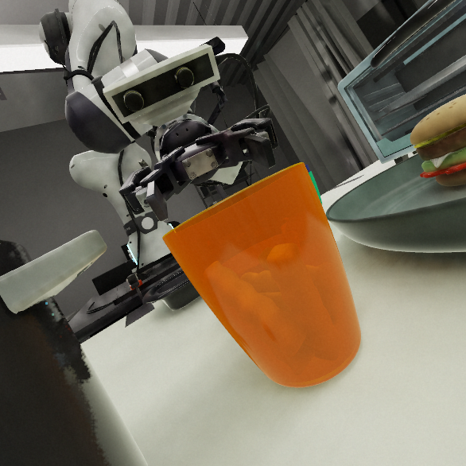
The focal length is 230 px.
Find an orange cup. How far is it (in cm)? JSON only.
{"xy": [287, 331], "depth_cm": 8.5}
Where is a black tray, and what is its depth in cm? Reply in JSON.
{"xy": [168, 291], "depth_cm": 28.5}
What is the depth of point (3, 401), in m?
0.04
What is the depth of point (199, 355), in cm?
16.3
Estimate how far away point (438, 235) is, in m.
0.10
